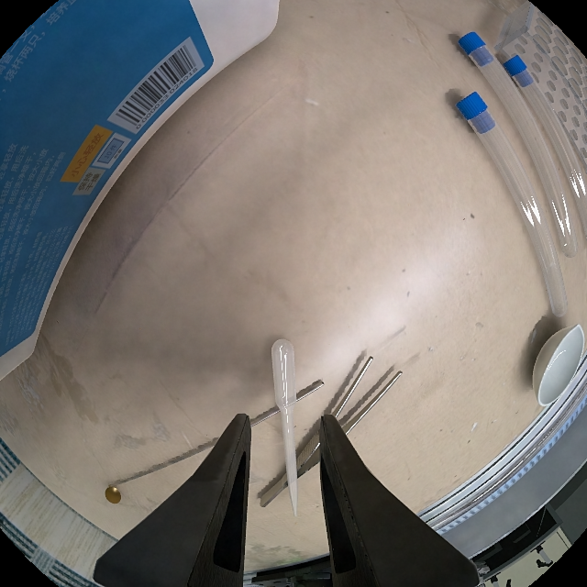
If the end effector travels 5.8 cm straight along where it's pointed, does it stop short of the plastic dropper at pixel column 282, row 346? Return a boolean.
False
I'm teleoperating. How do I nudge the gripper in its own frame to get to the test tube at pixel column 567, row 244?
Right: 18.8 cm; up: 7.4 cm; forward: 4.2 cm
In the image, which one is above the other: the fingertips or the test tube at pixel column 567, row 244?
The test tube at pixel column 567, row 244
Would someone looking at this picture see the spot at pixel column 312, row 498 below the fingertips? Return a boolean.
True
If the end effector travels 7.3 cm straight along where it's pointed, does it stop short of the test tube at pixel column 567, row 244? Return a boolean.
False
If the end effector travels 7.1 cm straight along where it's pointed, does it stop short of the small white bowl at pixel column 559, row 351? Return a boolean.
False
